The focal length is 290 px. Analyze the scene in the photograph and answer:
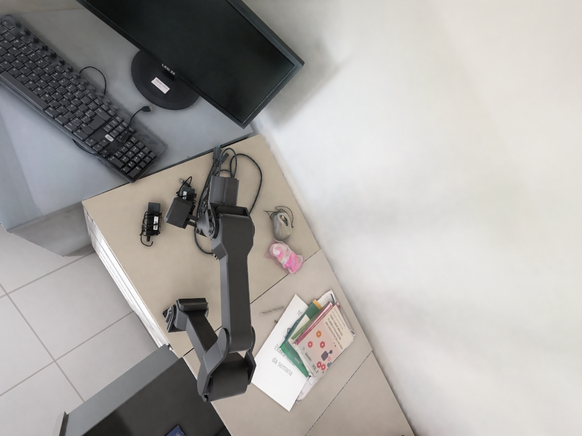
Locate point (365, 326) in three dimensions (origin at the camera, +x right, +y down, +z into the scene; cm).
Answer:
(29.8, 43.4, 116.3)

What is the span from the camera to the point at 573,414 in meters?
0.707

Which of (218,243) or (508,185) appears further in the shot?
(508,185)

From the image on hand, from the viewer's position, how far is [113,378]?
178.4cm

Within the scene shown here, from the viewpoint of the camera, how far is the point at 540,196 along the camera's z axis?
0.550m

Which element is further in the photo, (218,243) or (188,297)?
(188,297)

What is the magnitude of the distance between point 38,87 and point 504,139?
1027 mm

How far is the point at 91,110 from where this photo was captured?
74.7 centimetres

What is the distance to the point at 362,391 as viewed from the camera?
112.7 centimetres

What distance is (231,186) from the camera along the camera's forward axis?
562 mm

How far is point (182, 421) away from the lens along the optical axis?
1.061m

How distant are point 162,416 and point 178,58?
1.164 meters

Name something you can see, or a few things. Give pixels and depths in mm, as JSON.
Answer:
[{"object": "pink booklet", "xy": [323, 355], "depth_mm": 1005}, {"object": "white printed sheet", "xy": [288, 380], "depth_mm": 953}, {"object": "black monitor", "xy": [234, 37], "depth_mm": 680}, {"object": "black keyboard", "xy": [18, 49], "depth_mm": 685}]

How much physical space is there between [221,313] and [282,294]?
534 millimetres

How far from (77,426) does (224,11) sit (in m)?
1.112

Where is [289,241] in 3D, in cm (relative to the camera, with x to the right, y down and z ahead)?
(-0.5, 8.5, 104.7)

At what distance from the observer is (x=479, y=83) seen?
0.535 metres

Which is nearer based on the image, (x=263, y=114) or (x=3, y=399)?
(x=263, y=114)
